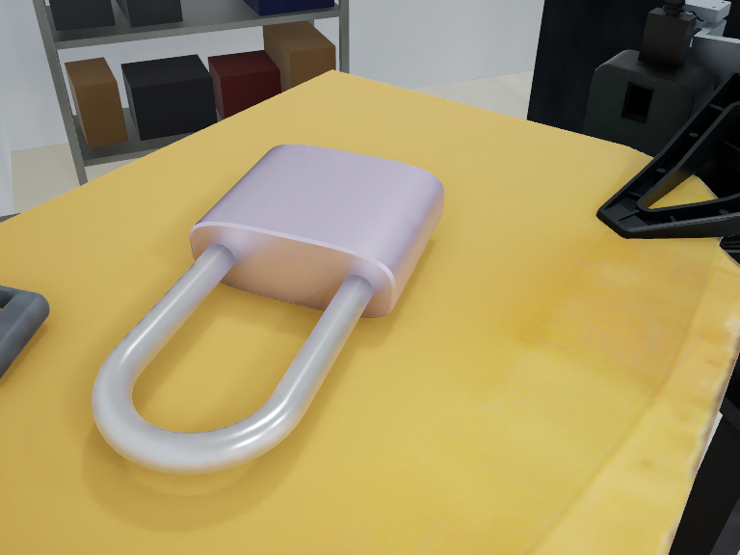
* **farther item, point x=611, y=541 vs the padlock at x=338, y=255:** the padlock at x=338, y=255
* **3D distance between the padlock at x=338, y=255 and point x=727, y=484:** 22.5 in
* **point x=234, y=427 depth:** 5.2 in
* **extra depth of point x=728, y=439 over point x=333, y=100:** 12.7 in
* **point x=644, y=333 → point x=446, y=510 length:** 2.8 in
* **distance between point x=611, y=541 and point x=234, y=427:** 2.8 in
